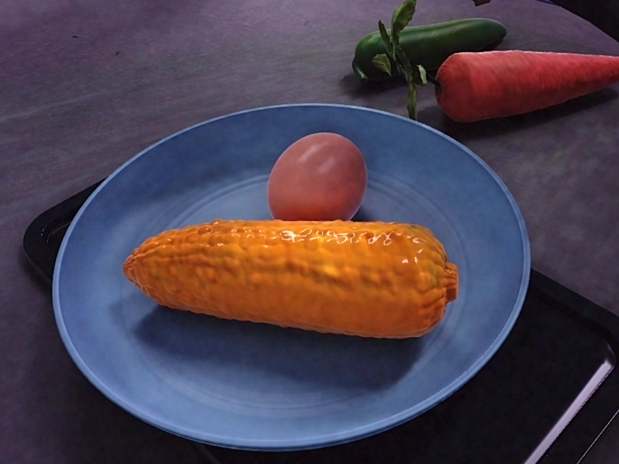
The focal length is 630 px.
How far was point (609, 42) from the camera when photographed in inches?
17.77

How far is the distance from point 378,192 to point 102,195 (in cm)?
13.7

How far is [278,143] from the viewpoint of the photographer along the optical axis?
350 mm

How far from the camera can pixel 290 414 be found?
236 millimetres

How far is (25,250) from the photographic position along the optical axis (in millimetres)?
316

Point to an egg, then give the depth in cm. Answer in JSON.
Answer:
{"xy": [308, 189], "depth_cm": 27.3}

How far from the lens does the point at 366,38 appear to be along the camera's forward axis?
0.41 meters

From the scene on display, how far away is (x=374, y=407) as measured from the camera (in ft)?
0.76

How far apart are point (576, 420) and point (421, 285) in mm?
80

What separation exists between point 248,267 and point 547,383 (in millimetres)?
127

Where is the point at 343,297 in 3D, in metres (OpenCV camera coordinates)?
(0.012, 0.024, 0.227)

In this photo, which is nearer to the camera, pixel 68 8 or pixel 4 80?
pixel 4 80

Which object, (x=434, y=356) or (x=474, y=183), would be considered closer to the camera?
(x=434, y=356)

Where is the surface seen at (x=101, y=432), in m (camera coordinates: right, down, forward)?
(-0.082, 0.080, 0.251)

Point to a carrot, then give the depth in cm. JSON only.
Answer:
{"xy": [491, 84], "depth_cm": 36.0}

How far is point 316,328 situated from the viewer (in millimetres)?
245

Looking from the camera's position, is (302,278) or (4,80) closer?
(302,278)

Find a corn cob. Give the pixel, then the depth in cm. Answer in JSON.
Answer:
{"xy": [288, 272], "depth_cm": 23.3}

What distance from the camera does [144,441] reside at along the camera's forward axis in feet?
0.81

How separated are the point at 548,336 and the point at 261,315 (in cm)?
12.1
